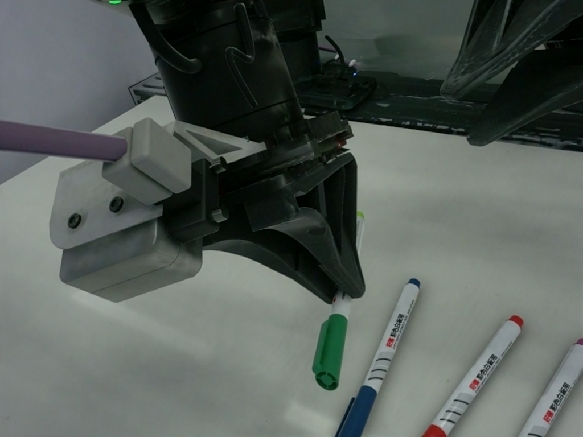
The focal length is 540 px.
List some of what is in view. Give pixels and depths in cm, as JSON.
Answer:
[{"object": "blue pen cap", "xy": [361, 402], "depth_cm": 31.5}, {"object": "green pen cap", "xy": [328, 374], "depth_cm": 25.8}]

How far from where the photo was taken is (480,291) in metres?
0.39

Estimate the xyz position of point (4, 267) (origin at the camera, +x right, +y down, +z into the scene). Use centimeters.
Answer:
(-27.5, 4.7, 51.7)

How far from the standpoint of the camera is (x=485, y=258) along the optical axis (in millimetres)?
413

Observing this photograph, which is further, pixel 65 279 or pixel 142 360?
pixel 142 360

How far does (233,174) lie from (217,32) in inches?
2.38

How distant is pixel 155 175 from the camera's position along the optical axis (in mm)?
145

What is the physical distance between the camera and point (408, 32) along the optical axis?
828 mm

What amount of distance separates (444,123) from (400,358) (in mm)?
317

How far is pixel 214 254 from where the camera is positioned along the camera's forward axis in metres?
0.48

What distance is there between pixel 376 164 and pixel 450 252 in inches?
6.13

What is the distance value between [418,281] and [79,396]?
25.1cm

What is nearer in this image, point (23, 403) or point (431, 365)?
point (431, 365)

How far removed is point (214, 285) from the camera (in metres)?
0.44

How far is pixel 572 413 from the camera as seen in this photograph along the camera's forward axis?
0.30 meters

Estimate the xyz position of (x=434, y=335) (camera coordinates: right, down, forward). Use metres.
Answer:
(0.096, 0.079, 0.361)

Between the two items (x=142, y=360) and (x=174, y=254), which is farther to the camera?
(x=142, y=360)

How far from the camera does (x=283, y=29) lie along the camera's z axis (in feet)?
2.08
